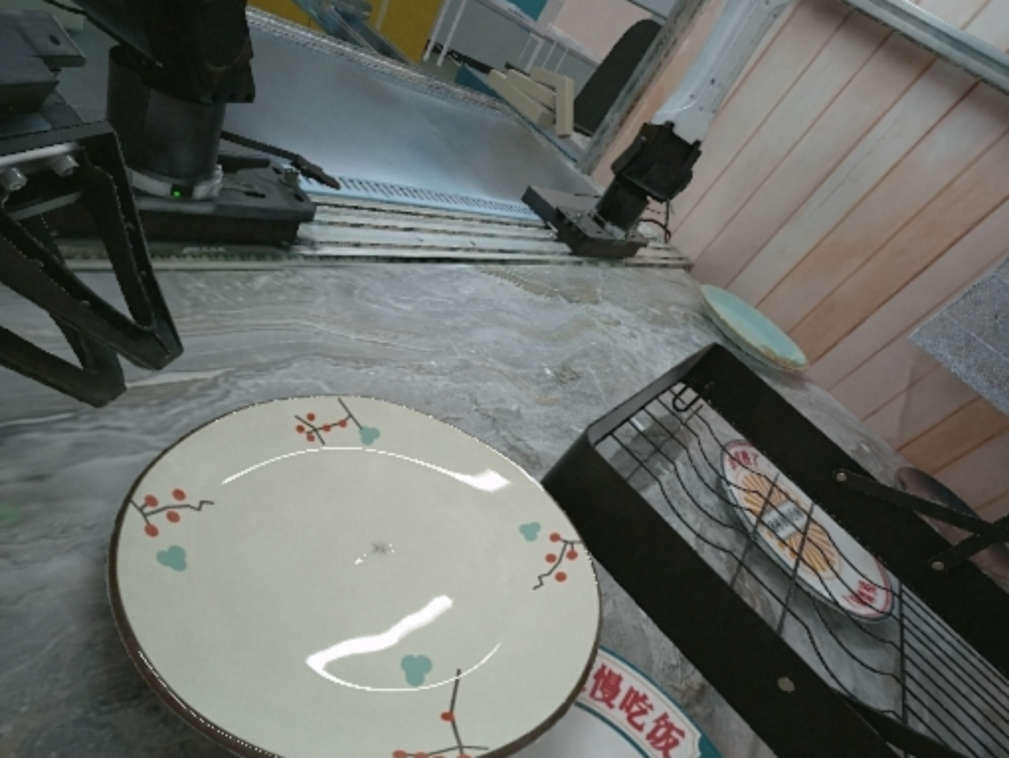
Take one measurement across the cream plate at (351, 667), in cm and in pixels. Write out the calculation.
Real size ≈ 18.3 cm
Edges: (122, 501), (583, 685)
Apparent size = √((583 − 122)² + (685 − 501)²) = 496 px
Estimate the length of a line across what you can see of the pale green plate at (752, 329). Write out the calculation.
Real size ≈ 19.1 cm
Edges: (700, 293), (805, 372)
Apparent size = √((805 − 700)² + (372 − 293)²) = 131 px
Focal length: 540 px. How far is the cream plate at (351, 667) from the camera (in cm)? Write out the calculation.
Distance = focal length × real size / apparent size = 540 × 18.3 / 496 = 19.9 cm
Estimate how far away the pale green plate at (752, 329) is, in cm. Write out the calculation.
Distance = focal length × real size / apparent size = 540 × 19.1 / 131 = 78.7 cm
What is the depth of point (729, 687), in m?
0.271
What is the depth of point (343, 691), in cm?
18.1
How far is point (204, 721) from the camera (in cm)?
14.7
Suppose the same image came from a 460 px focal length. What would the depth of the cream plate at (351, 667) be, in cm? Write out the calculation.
Distance = focal length × real size / apparent size = 460 × 18.3 / 496 = 17.0 cm
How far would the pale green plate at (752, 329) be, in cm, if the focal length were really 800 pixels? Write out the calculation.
Distance = focal length × real size / apparent size = 800 × 19.1 / 131 = 116.6 cm
